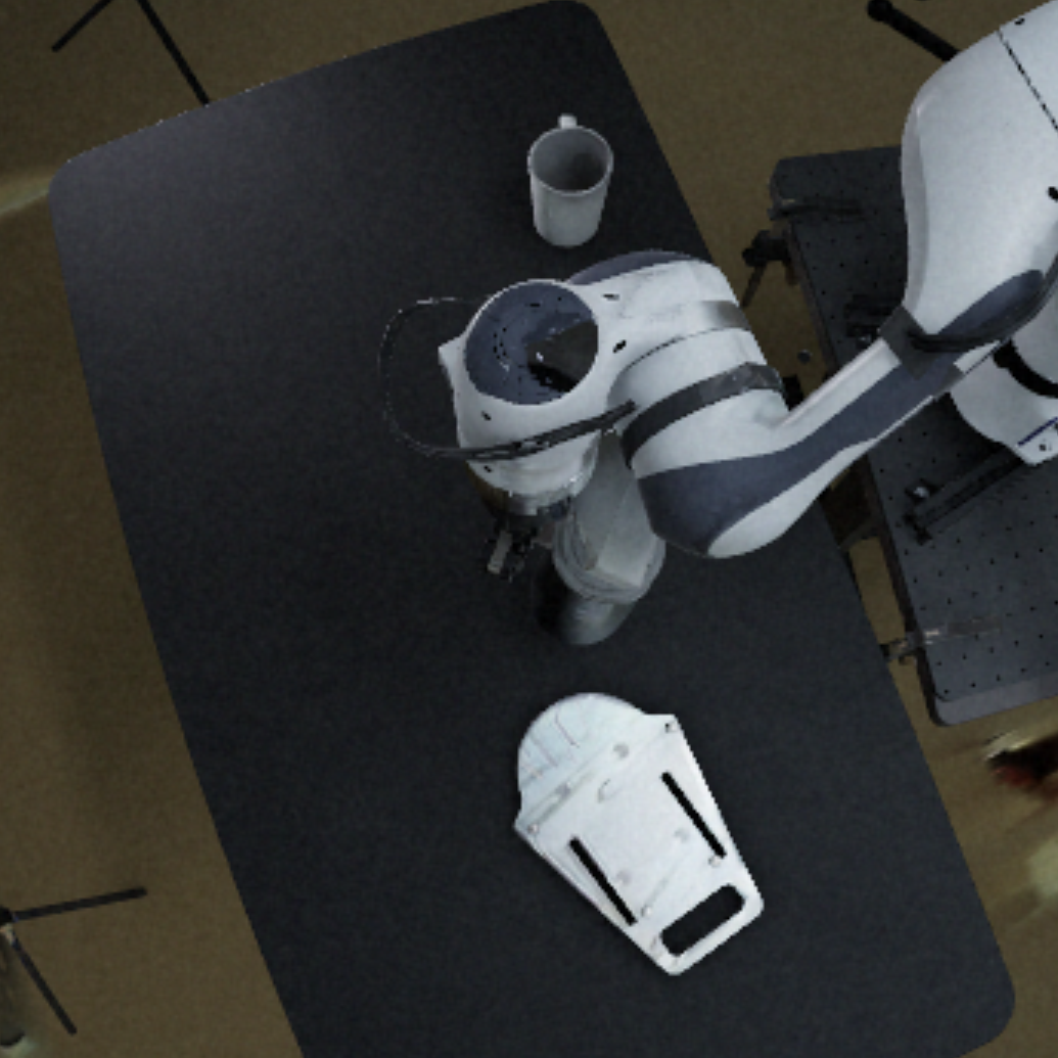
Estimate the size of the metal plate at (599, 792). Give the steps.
Real span ≈ 28.0 cm
Edge pixels: (538, 717), (744, 924)
Span in pixels = sqrt((744 - 538)^2 + (924 - 717)^2) = 292 px
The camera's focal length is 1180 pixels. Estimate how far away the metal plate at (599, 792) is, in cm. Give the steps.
Depth = focal length * real span / span in pixels = 1180 * 28.0 / 292 = 113.2 cm
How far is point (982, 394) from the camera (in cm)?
115.1
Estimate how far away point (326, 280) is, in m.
1.176
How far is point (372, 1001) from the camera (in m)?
1.072
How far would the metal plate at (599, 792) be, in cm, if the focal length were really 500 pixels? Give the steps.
Depth = focal length * real span / span in pixels = 500 * 28.0 / 292 = 47.9 cm
